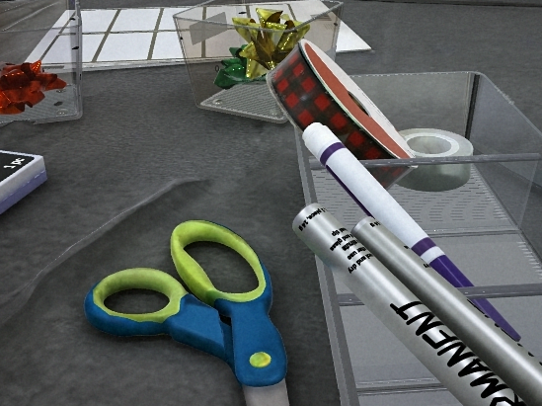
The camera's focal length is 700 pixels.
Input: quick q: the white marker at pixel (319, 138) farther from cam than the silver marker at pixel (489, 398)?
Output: Yep
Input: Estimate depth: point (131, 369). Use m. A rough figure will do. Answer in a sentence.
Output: Point (131, 369) appears at a camera distance of 0.29 meters.
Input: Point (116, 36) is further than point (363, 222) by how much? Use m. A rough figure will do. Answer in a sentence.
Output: Seen from the camera, point (116, 36) lies further off than point (363, 222) by about 0.47 meters.
